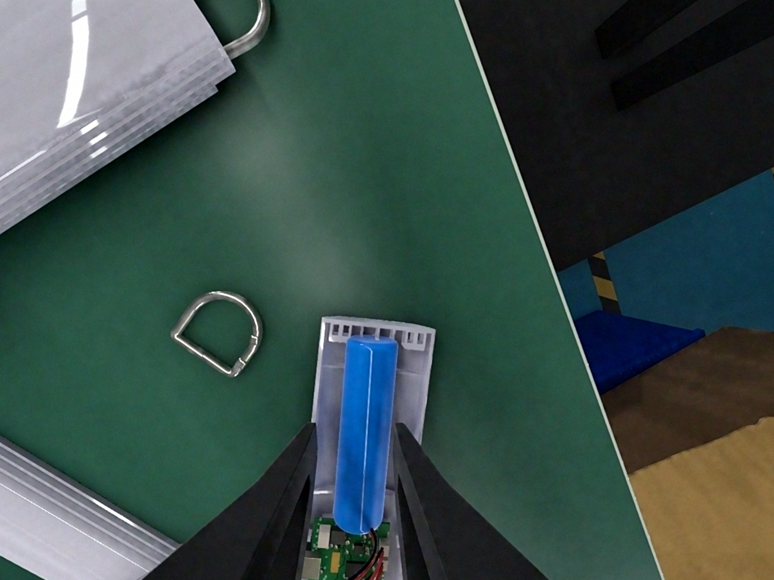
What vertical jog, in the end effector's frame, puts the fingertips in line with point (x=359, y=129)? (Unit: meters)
up 0.094 meters
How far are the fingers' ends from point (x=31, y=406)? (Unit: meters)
0.131 meters
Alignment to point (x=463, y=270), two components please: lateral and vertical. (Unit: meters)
right 0.042 meters, then up 0.046 meters
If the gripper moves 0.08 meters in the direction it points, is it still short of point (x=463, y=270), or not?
no
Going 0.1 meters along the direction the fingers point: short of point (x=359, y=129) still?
no
